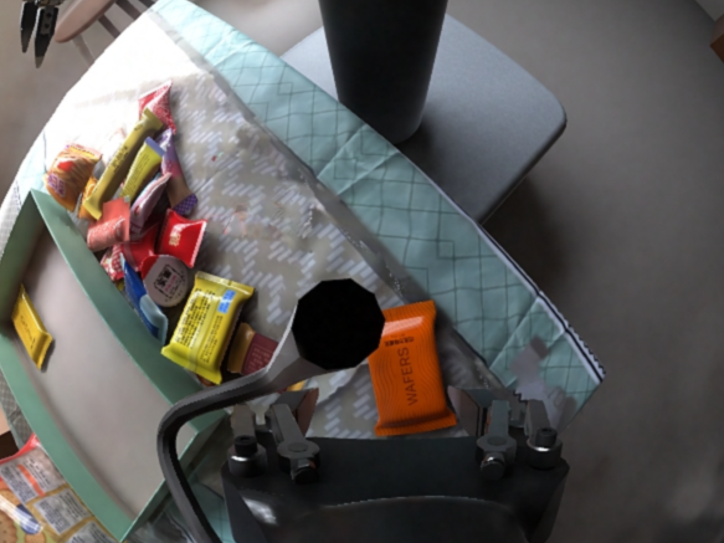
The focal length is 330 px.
How far is the orange biscuit packet at 409,365 from where the picture was taken?
A) 50.7cm B) 5.4cm C) 11.4cm D) 24.1cm
D) 24.1cm
Depth comparison between the point at 160,277 and the stool at 80,42: which is farther?
A) the point at 160,277 B) the stool at 80,42
B) the stool at 80,42
Along the viewing direction, how far away is the white lid jelly cup at 162,269?
A) 50.3cm B) 25.5cm C) 12.9cm
B) 25.5cm
does the camera sit more than 10cm from the long salmon pink packet at 118,220
A) Yes B) No
A) Yes
The yellow snack packet at 211,303 is how far from the camera?
A) 25.2cm B) 7.1cm C) 13.4cm D) 47.5cm
A) 25.2cm
Relative to the point at 396,465, how far back does the point at 410,180 sit?
A) 19.7cm B) 91.7cm C) 54.9cm D) 32.9cm
A) 19.7cm
What depth does the camera see the point at 183,163 at?
A) 110.0cm B) 28.7cm C) 56.2cm D) 14.6cm
B) 28.7cm
